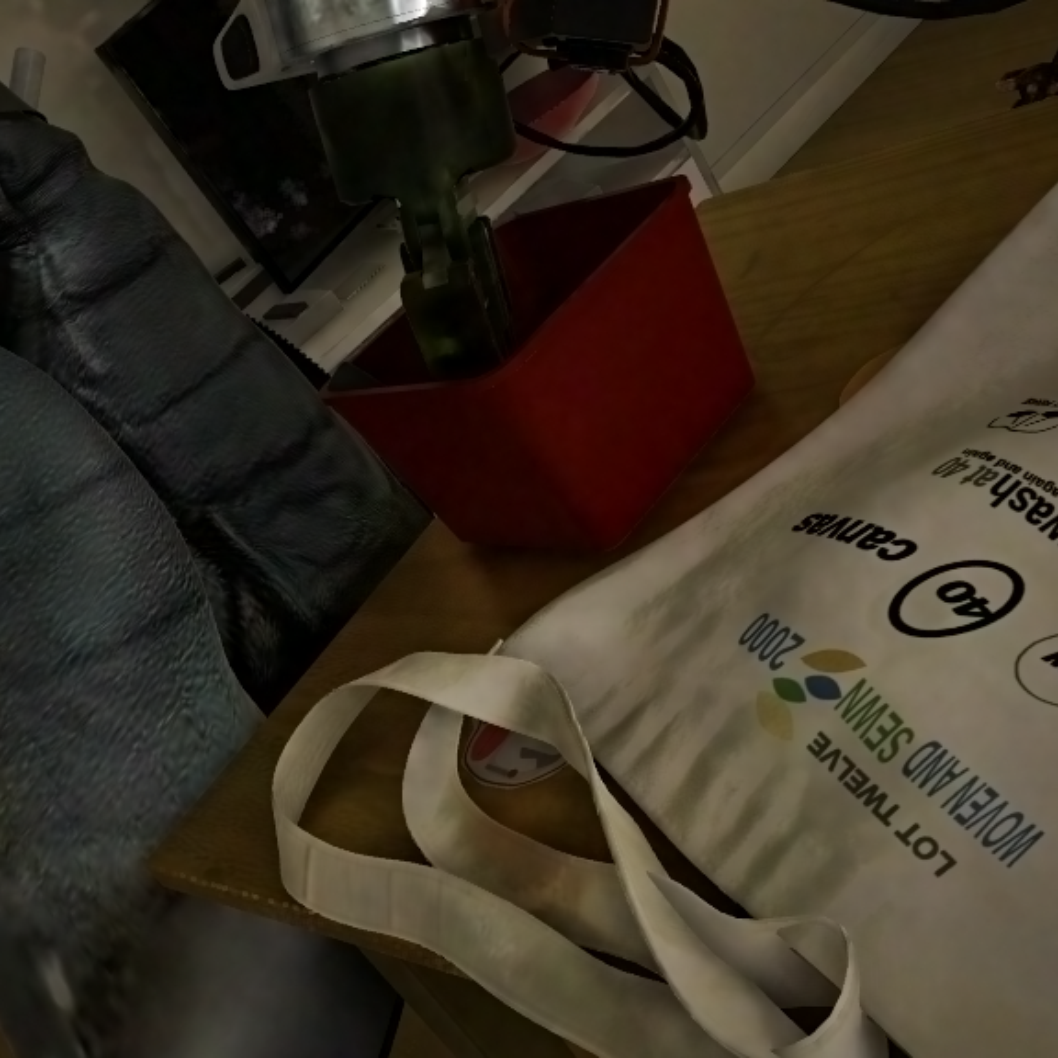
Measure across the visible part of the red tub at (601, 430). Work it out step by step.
Actual span ~ 15.9 cm
Edge pixels: (428, 505), (706, 242)
Span in pixels = sqrt((706 - 428)**2 + (505 - 242)**2) = 383 px
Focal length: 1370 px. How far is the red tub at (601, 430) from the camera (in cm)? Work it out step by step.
Depth = focal length * actual span / span in pixels = 1370 * 15.9 / 383 = 56.9 cm
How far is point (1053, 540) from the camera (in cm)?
38.4
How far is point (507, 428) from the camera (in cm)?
50.5
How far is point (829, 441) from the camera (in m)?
0.508
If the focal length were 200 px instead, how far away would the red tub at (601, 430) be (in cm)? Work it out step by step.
Depth = focal length * actual span / span in pixels = 200 * 15.9 / 383 = 8.3 cm
